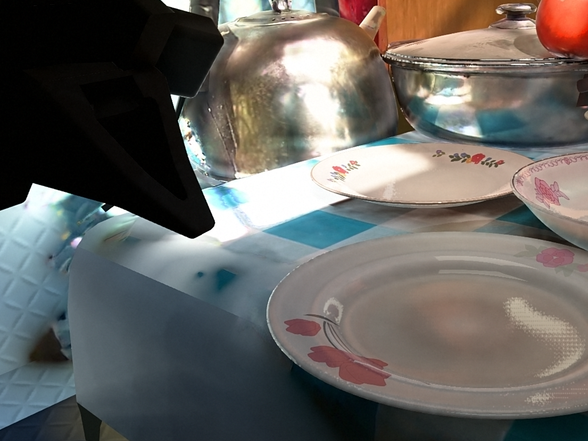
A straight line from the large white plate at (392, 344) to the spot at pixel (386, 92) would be 46.9 cm long.
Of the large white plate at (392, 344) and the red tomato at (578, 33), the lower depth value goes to the large white plate.
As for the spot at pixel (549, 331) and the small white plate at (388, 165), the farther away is the small white plate at (388, 165).
